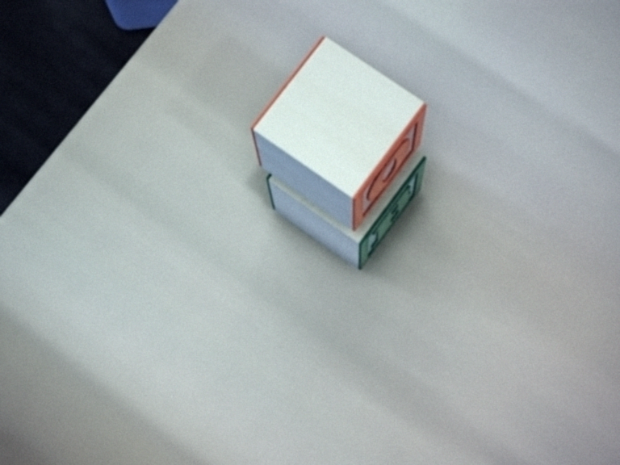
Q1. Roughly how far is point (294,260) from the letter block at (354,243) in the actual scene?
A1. Estimated: 32 millimeters.

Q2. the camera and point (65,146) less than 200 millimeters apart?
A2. no

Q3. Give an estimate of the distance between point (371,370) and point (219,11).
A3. I get 115 millimeters.

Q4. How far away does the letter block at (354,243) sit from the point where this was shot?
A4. Depth: 300 millimeters.

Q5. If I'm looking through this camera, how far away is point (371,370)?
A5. Point (371,370) sits about 318 millimeters away.

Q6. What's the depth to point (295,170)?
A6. 282 millimeters, roughly.

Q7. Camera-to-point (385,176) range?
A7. Looks like 290 millimeters.

